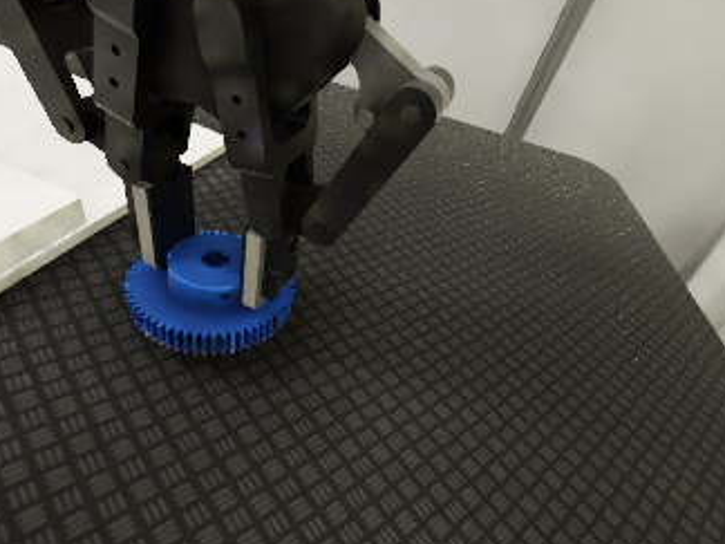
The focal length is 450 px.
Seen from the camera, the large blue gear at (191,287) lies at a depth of 17 cm.
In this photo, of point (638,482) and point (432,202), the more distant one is point (432,202).
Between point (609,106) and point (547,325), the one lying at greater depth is point (609,106).
